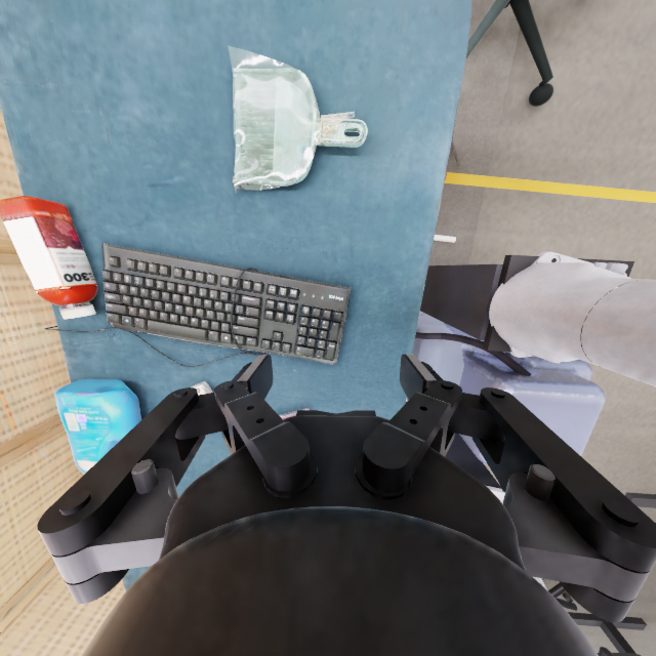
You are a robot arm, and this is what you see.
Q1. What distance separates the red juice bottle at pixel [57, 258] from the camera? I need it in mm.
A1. Depth: 359 mm.

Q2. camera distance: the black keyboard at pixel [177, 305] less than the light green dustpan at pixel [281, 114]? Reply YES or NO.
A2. NO

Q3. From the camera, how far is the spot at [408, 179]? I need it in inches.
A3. About 14.2 in from the camera.

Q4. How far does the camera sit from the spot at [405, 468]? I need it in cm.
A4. 5.4 cm or so.

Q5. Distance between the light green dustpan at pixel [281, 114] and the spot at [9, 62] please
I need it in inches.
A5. I'd say 16.6 in.

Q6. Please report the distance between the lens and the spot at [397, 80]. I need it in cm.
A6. It's about 32.9 cm away.

